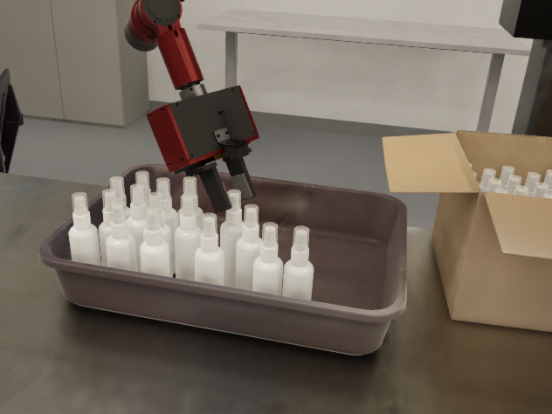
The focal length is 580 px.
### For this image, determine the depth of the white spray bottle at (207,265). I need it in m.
That's 0.757m.

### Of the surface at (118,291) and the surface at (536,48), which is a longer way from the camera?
The surface at (536,48) is the more distant one.

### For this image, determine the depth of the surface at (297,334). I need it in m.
Around 0.745m.

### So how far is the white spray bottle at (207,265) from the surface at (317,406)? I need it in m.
Approximately 0.225m.

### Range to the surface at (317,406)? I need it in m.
The surface at (317,406) sits about 0.671m away.

